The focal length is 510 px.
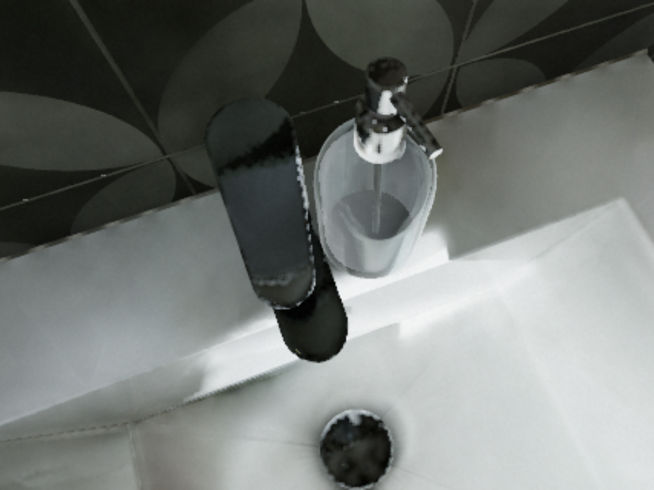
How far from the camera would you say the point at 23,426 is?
0.384 metres

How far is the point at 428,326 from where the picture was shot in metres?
0.506

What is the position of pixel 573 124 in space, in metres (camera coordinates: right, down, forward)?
(0.216, -0.105, 0.434)

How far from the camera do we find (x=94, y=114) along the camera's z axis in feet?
0.989

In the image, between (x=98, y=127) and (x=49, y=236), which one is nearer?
(x=98, y=127)

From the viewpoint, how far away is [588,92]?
0.445 metres

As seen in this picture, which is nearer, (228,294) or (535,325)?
(228,294)

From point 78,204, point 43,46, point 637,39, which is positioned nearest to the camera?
point 43,46

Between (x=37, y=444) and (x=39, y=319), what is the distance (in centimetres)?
10.9

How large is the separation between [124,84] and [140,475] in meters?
0.352

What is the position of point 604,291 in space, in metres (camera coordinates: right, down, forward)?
(0.239, 0.040, 0.427)

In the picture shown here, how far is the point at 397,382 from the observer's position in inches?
19.29

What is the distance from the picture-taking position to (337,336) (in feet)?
0.891

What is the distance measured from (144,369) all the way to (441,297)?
10.65 inches

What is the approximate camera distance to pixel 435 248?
0.398 metres

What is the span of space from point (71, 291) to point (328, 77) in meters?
0.254

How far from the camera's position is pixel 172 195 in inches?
16.07
